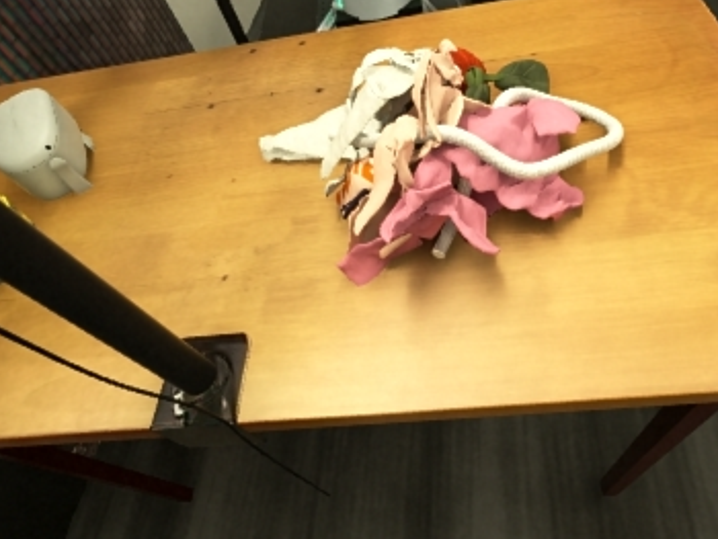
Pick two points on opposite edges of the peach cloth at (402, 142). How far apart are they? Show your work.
True span ≈ 17.5 cm
Edge pixels: (341, 214), (460, 76)
Span in the image = √((460 - 341)² + (214 - 76)²) = 182 px
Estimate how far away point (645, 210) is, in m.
0.46
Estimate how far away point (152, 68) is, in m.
0.77
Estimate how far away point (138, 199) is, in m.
0.59
